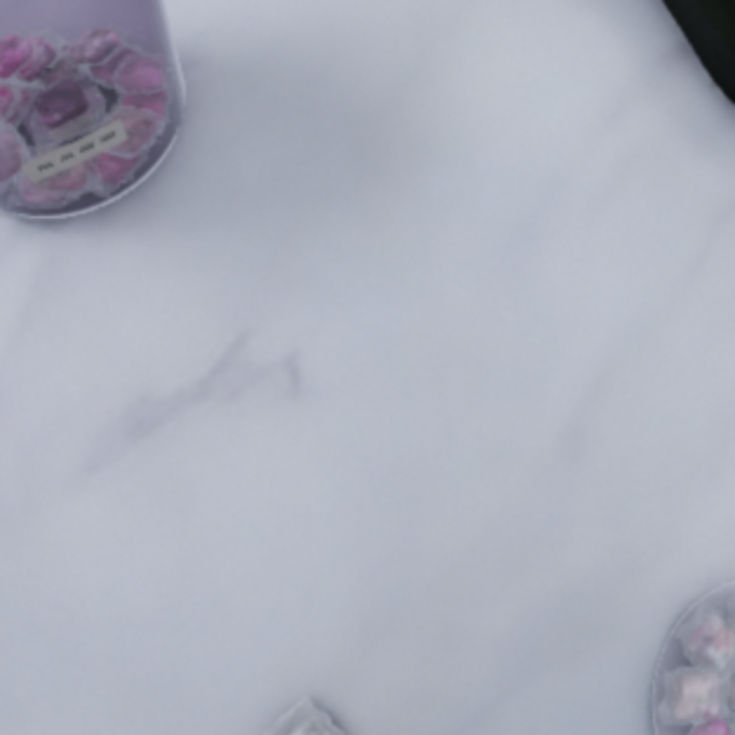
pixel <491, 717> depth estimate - 18 centimetres.
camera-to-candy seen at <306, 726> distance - 17 centimetres.
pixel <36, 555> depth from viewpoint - 19 centimetres.
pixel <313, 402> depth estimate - 20 centimetres.
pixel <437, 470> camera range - 20 centimetres.
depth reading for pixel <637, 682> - 19 centimetres.
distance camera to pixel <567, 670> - 19 centimetres.
